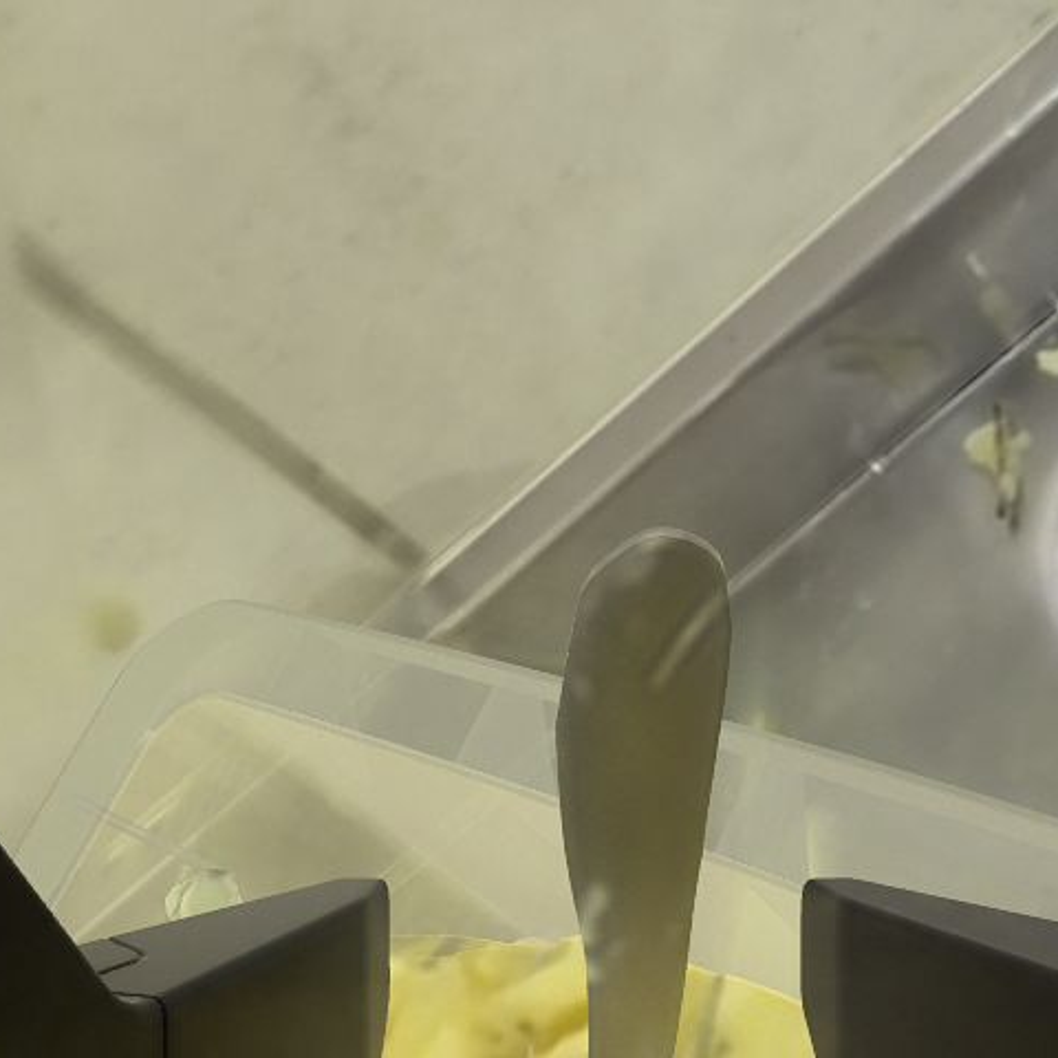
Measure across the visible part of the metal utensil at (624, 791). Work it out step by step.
Physical size ≈ 1.7 cm
Edges: (558, 782), (709, 803)
Size in the image = √((709 − 558)² + (803 − 782)²) = 152 px
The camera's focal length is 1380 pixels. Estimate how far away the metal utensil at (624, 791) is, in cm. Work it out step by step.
Depth = focal length × physical size ÷ size in the image = 1380 × 1.7 ÷ 152 = 15.4 cm
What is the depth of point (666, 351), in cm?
37.4
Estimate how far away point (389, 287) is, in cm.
32.9
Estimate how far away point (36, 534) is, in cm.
33.2
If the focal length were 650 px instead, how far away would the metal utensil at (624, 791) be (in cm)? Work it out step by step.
Depth = focal length × physical size ÷ size in the image = 650 × 1.7 ÷ 152 = 7.3 cm
